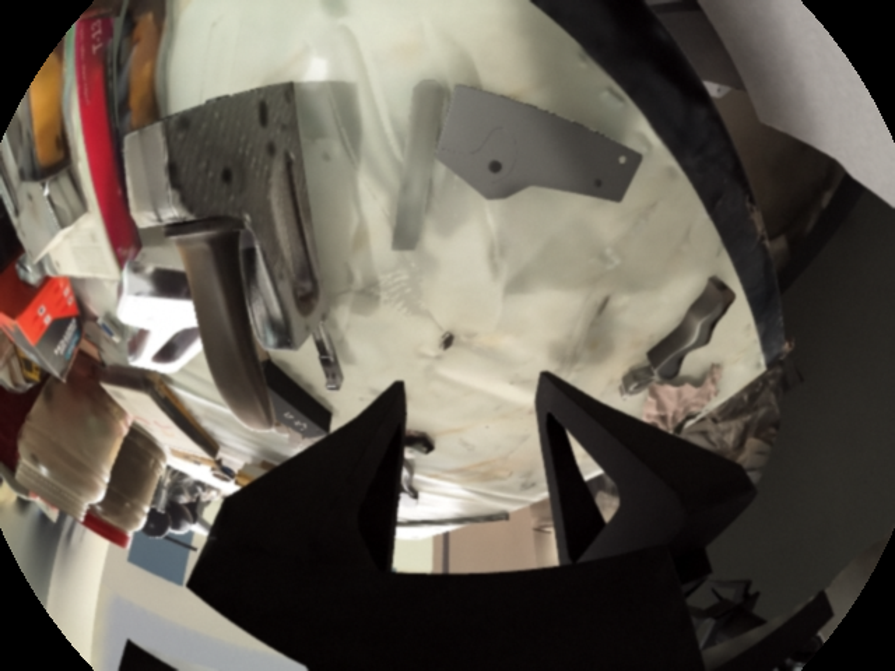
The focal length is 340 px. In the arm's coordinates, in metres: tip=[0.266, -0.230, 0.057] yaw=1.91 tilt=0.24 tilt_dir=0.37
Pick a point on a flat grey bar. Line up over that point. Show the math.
Flat grey bar: pixel (428, 99)
Going straight down, the gripper lands at: (460, 241)
Gap right in the image: about -0.016 m
Gap up in the image: about 0.082 m
Image right, in the arm's axes = (cos(yaw), sin(yaw)) = (cos(1.91), sin(1.91)) = (-0.333, 0.943)
Image up, in the arm's axes = (-sin(yaw), cos(yaw)) = (-0.943, -0.333)
Move = gap right * image right + gap up * image up = -0.016 * (-0.333, 0.943) + 0.082 * (-0.943, -0.333) = (-0.072, -0.042) m
Goal = tip + move = (0.266, -0.230) + (-0.072, -0.042) = (0.194, -0.272) m
Length of the move = sqrt((-0.072)^2 + (-0.042)^2) = 0.083 m
Already lined up (within 0.02 m)? 0.083 >= 0.02, so no
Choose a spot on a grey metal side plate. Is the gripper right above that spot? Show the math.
Grey metal side plate: pixel (481, 139)
Going straight down, the gripper lands at: (460, 241)
Gap right in the image: about 0.007 m
Gap up in the image: about 0.066 m
Image right, in the arm's axes = (cos(yaw), sin(yaw)) = (cos(1.91), sin(1.91)) = (-0.333, 0.943)
Image up, in the arm's axes = (-sin(yaw), cos(yaw)) = (-0.943, -0.333)
Move = gap right * image right + gap up * image up = 0.007 * (-0.333, 0.943) + 0.066 * (-0.943, -0.333) = (-0.065, -0.015) m
Goal = tip + move = (0.266, -0.230) + (-0.065, -0.015) = (0.201, -0.245) m
Length of the move = sqrt((-0.065)^2 + (-0.015)^2) = 0.067 m
Lined up (within 0.02 m)? 0.067 >= 0.02, so no
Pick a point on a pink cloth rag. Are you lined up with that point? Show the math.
Pink cloth rag: pixel (657, 408)
Going straight down, the gripper lands at: (460, 241)
Gap right in the image: about 0.220 m
Gap up in the image: about -0.179 m
Image right, in the arm's axes = (cos(yaw), sin(yaw)) = (cos(1.91), sin(1.91)) = (-0.333, 0.943)
Image up, in the arm's axes = (-sin(yaw), cos(yaw)) = (-0.943, -0.333)
Move = gap right * image right + gap up * image up = 0.220 * (-0.333, 0.943) + (-0.179) * (-0.943, -0.333) = (0.096, 0.267) m
Goal = tip + move = (0.266, -0.230) + (0.096, 0.267) = (0.362, 0.037) m
Length of the move = sqrt(0.096^2 + 0.267^2) = 0.284 m
Lined up (within 0.02 m)? 0.284 >= 0.02, so no
